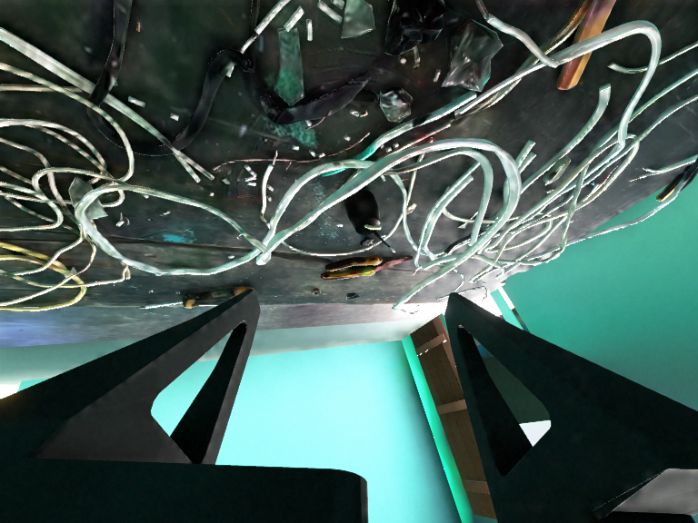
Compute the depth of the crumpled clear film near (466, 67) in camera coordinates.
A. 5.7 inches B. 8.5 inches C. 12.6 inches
B
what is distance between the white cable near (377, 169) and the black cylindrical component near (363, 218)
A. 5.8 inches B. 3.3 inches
A
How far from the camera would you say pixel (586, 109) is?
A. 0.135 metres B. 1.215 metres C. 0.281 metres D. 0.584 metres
C
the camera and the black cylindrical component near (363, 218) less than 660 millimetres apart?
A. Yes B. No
A
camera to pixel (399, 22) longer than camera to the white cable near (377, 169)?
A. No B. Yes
B
